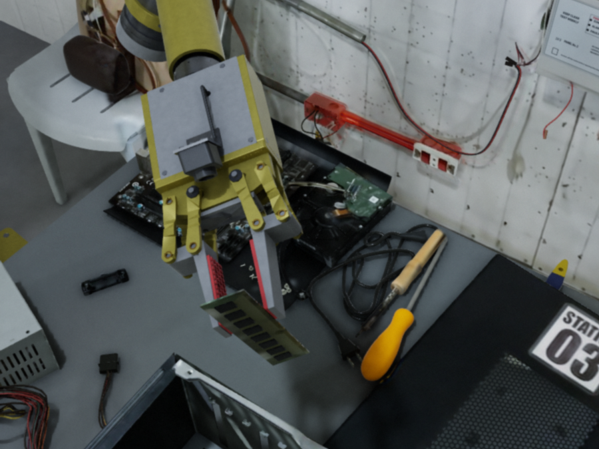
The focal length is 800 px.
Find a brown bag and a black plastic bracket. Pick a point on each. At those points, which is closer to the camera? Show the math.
Brown bag: at (110, 73), depth ≈ 171.7 cm
Black plastic bracket: at (91, 286), depth ≈ 104.1 cm
Comparison: 104.1 < 171.7
Answer: black plastic bracket
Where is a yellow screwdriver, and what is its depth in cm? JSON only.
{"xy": [388, 348], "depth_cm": 95.5}
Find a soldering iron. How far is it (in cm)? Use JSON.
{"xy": [430, 249], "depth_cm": 107.3}
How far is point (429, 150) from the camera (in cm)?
187.2
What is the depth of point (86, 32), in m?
1.825
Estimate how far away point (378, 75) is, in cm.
187.6
